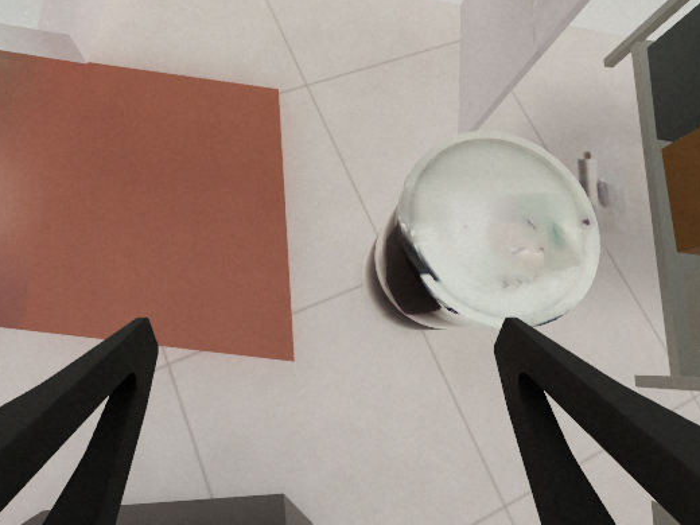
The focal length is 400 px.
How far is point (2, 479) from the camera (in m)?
0.06
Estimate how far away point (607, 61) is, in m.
1.29
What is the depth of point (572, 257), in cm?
65.7
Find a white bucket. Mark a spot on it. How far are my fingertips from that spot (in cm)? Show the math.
Where the fingertips would meet: at (326, 332), depth: about 11.6 cm
White bucket: at (497, 232), depth: about 65.4 cm
Ahead = object depth - fingertip depth = 65.4 - 11.6 = 53.8 cm
Right of the fingertips: about 29.1 cm
Down from the fingertips: about -6.1 cm
Straight-line distance = sqrt(ahead^2 + right^2 + down^2) = sqrt(53.8^2 + 29.1^2 + (-6.1)^2) = 61.5 cm
